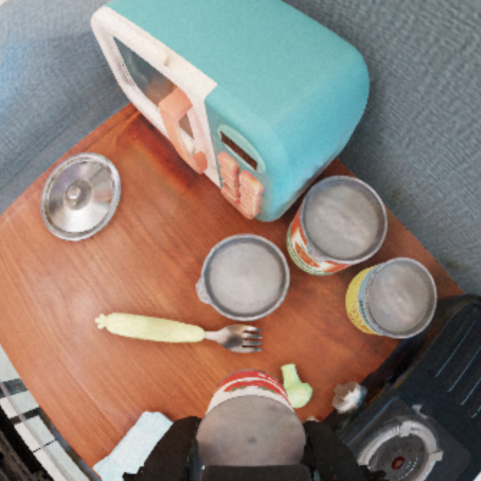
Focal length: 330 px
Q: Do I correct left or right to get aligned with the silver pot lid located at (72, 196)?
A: left
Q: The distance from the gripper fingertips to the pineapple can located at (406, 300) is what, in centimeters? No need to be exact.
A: ~18 cm
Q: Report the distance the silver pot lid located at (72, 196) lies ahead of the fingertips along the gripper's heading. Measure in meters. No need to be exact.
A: ~0.17 m
